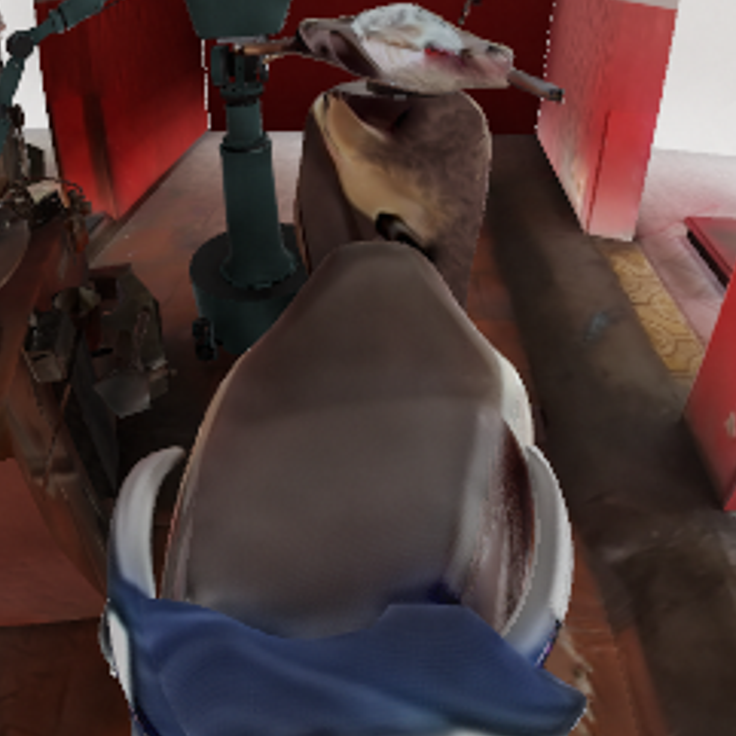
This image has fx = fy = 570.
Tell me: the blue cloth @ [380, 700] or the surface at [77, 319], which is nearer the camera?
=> blue cloth @ [380, 700]
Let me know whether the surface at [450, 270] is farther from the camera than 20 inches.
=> Yes
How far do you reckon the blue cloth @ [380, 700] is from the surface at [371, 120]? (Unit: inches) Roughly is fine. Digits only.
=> 40
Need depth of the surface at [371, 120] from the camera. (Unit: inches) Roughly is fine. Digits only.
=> 41
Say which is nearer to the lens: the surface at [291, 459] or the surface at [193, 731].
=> surface at [193, 731]
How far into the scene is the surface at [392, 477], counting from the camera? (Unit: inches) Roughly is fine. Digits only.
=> 18
